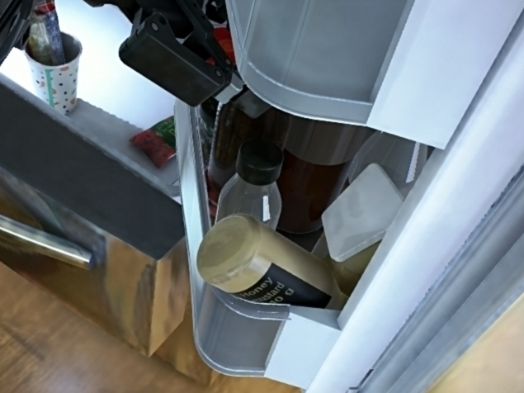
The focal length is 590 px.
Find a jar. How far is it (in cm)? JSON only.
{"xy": [257, 266], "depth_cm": 37.8}
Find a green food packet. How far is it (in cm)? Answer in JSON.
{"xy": [163, 130], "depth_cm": 93.6}
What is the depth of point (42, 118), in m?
0.733
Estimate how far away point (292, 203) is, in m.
0.525
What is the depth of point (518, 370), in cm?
37.1
